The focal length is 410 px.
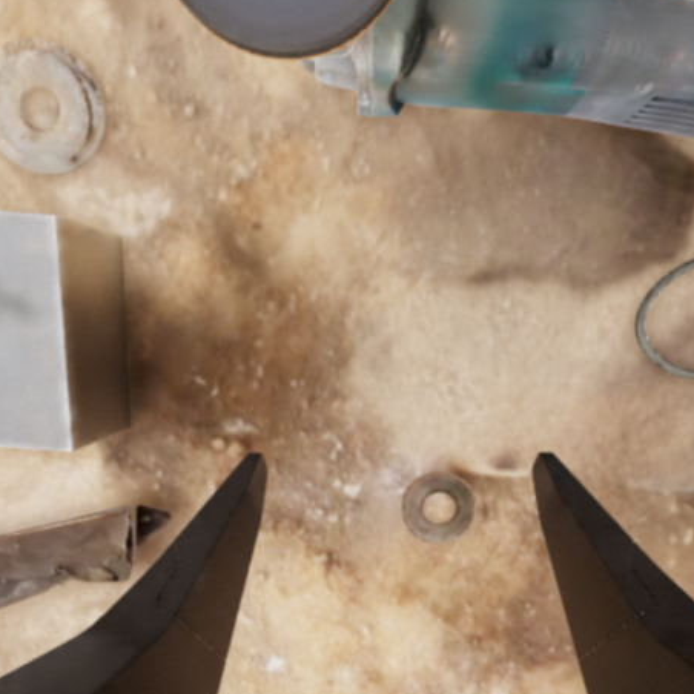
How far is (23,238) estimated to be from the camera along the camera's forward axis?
25.0 centimetres

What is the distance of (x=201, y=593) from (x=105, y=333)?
23.3 centimetres

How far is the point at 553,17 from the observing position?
210 mm

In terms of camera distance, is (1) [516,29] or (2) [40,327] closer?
(1) [516,29]

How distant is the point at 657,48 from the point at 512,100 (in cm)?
7.0

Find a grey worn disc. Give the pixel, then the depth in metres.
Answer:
[76, 140], 0.302 metres

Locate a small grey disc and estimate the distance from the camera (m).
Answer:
[441, 533], 0.281 m

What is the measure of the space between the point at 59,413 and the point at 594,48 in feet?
1.14

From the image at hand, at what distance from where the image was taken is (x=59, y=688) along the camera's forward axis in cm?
6.4

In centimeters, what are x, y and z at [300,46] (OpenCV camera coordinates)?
(-1.4, -11.7, 18.9)

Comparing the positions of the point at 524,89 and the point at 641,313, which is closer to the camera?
the point at 524,89

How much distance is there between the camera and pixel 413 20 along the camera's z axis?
216 millimetres

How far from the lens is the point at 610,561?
81 millimetres

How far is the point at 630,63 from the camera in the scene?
0.691 feet

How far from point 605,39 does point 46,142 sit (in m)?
0.33

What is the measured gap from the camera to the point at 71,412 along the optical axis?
25.3 centimetres

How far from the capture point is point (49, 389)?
253mm

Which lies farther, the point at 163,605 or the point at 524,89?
the point at 524,89

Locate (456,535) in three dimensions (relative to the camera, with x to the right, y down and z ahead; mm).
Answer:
(88, 148, 280)
